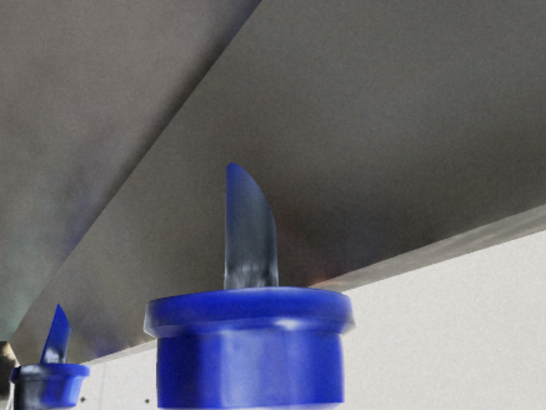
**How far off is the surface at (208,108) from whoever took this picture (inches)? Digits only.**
4.8

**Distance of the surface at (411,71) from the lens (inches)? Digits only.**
3.1

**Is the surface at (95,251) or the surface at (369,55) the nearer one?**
surface at (369,55)

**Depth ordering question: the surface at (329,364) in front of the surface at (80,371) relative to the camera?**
Yes.

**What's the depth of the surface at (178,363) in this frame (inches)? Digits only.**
3.8

